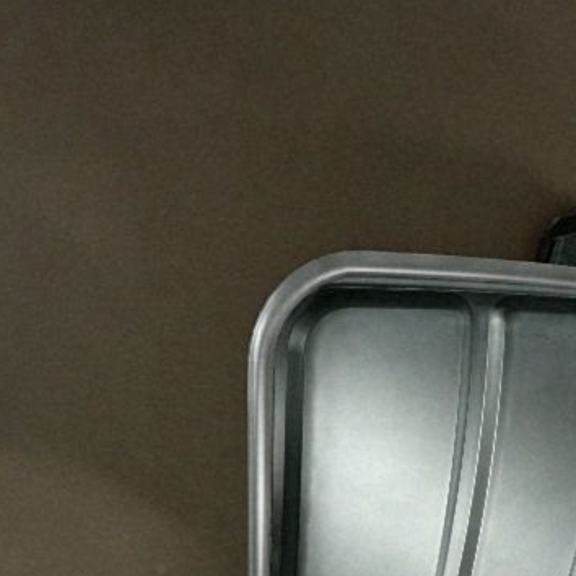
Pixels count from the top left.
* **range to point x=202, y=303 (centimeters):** 16
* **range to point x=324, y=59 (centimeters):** 16
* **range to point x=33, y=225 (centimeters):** 15
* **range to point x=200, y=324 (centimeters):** 16
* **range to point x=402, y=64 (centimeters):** 16
